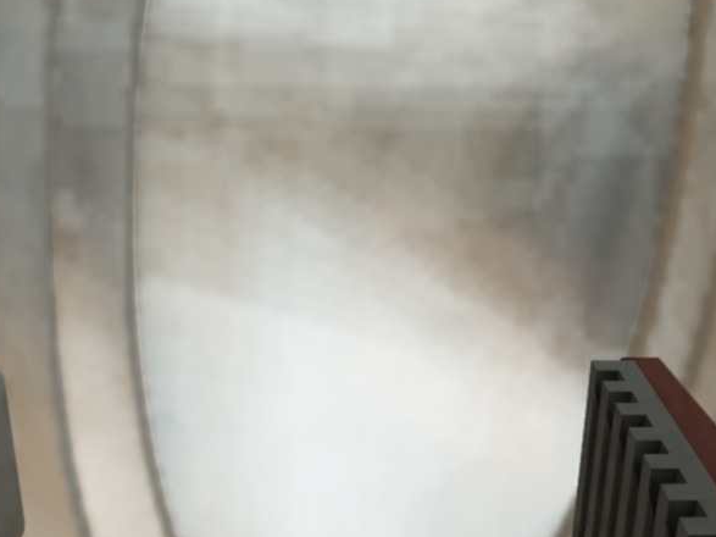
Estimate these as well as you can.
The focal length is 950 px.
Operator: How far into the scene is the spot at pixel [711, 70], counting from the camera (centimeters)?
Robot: About 29.8 cm.
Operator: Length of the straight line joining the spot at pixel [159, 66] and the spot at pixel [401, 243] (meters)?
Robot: About 0.081 m.
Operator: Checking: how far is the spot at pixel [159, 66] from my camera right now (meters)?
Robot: About 0.178 m.
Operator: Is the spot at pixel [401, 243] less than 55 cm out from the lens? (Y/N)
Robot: Y.
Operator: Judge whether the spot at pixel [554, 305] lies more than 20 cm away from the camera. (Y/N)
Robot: Y.
